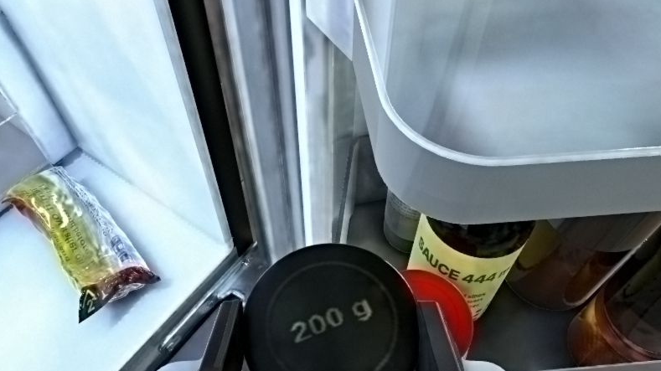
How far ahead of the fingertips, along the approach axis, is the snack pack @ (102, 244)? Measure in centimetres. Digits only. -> 25
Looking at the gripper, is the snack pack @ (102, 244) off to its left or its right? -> left
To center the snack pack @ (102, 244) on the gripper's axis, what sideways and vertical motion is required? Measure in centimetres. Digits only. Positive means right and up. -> -19, -10
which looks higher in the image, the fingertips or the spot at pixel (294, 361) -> the fingertips
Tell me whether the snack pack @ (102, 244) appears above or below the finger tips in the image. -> above
